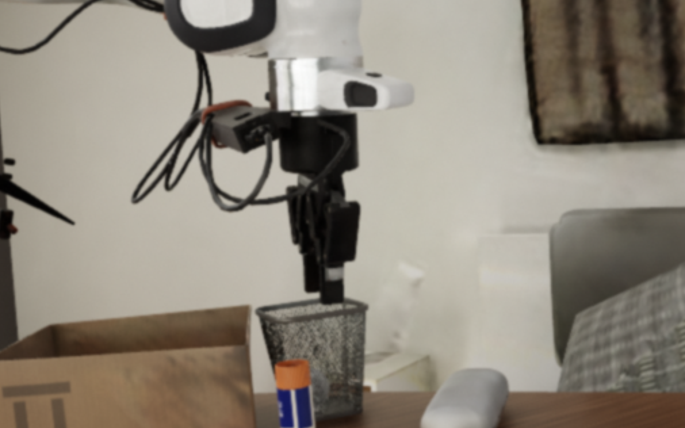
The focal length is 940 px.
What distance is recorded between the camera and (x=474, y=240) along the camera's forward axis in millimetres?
2617

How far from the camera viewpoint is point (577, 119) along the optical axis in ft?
7.951

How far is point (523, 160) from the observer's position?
8.283 feet

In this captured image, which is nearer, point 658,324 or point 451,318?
point 658,324

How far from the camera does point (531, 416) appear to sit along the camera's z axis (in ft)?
2.896

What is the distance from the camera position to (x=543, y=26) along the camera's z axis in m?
2.455

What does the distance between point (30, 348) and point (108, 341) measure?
0.306 ft

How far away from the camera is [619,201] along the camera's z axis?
2401mm

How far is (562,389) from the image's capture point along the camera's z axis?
1.949 m

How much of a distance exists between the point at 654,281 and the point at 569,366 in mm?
252

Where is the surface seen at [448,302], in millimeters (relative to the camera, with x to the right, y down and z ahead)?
(303, 252, 2674)

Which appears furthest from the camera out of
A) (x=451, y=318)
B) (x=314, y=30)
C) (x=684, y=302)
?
(x=451, y=318)

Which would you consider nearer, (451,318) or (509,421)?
(509,421)

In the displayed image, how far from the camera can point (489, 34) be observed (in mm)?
2545

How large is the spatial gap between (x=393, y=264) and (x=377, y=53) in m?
0.617

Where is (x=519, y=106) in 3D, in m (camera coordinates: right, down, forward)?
(0.474, -0.289, 2.518)

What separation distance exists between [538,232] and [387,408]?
1.641m

